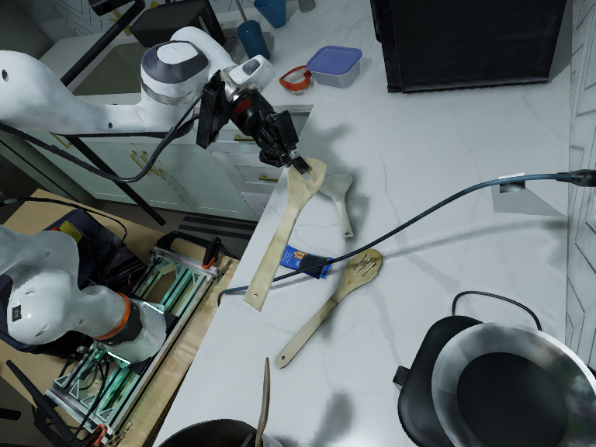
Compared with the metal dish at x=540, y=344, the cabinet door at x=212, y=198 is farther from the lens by 1615 millimetres.
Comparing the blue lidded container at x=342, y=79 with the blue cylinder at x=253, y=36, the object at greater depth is the blue cylinder.
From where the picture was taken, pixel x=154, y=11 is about 1314 millimetres away.
